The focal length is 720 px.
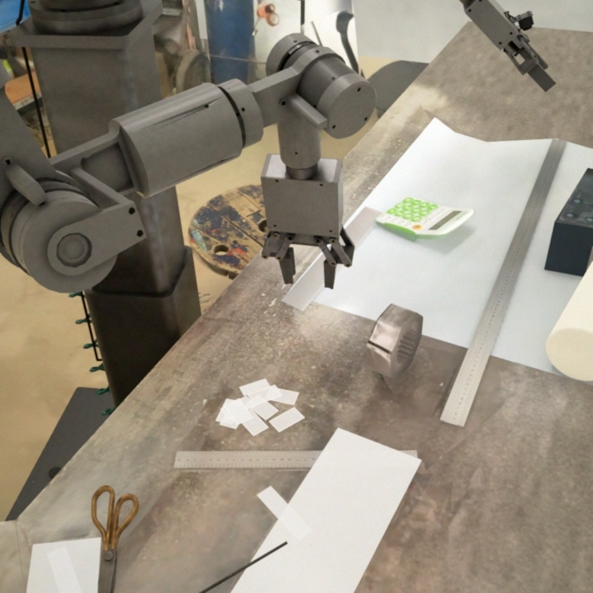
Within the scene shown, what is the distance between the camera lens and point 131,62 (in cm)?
88.5

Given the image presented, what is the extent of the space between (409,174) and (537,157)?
0.282 meters

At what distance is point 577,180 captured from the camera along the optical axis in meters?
1.447

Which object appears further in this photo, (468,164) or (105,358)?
(468,164)

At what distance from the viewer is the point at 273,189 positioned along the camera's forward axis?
841mm

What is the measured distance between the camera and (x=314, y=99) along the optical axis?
0.664 metres

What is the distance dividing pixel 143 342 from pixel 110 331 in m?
0.054

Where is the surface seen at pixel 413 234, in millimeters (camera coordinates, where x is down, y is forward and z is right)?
(-109, 1279, 207)

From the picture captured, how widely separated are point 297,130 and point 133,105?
26.1 centimetres

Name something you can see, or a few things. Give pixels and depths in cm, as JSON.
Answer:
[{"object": "flat white rectangular sheet", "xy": [87, 565], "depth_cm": 80.4}, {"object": "long light grey strip", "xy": [315, 284], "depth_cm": 119.8}, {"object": "long steel ruler", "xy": [458, 412], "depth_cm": 96.2}, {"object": "grey octagonal block", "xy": [399, 344], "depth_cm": 97.6}, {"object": "wide white strip", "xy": [341, 530], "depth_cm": 82.6}, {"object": "short ruler", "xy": [190, 461], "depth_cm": 91.3}]

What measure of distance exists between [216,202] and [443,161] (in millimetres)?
616

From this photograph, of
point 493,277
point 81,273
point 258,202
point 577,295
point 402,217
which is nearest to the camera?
point 81,273

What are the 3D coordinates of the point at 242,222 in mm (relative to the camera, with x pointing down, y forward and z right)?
(-184, 1789, -134)

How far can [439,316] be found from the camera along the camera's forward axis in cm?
112.7

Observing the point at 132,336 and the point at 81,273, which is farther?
the point at 132,336

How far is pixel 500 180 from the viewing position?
145.7 cm

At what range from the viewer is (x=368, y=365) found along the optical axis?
99.7 cm

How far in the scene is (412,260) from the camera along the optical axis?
1.247 meters
